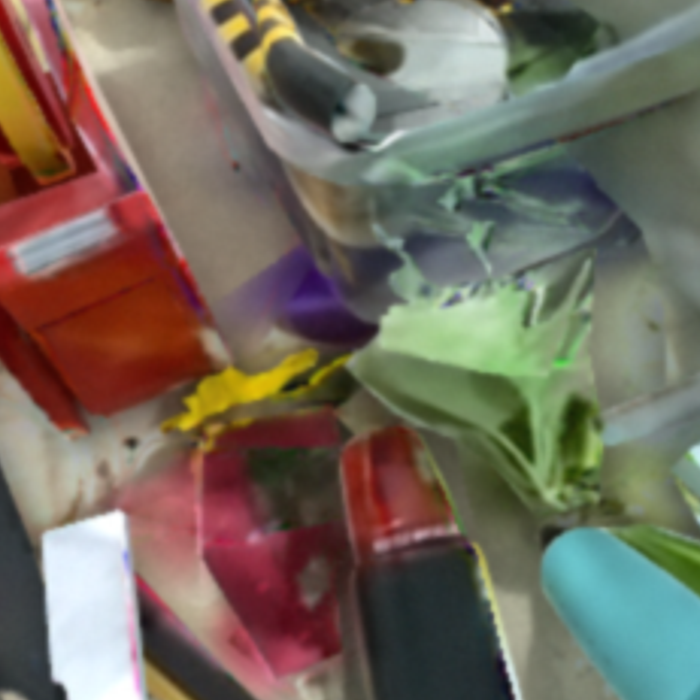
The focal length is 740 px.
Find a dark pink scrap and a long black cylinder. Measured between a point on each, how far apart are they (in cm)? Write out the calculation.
Dark pink scrap: pixel (265, 550), depth ≈ 24.9 cm
Long black cylinder: pixel (450, 637), depth ≈ 19.5 cm
Offset across the image ≈ 6.0 cm
Depth offset = 24.9 - 19.5 = 5.4 cm
Distance = √(offset across the image² + depth offset²) = √(6.0² + 5.4²) = 8.1 cm
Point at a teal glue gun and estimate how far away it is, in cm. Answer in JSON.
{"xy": [689, 683], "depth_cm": 16.1}
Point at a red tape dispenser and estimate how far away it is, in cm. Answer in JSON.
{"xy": [40, 177], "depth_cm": 26.2}
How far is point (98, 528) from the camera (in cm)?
24.1
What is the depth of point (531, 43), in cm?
22.3
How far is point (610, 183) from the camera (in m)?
0.24
